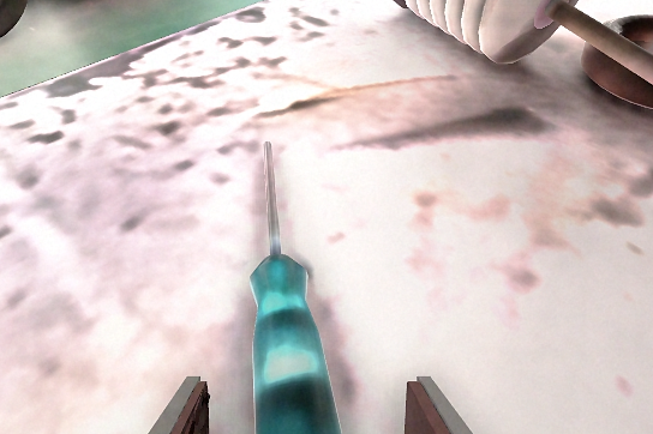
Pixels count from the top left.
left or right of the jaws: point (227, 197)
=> left
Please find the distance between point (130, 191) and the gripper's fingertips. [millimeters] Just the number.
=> 127
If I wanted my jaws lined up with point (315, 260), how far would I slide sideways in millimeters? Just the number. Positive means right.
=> +3
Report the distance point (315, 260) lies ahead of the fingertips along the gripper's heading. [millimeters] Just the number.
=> 54
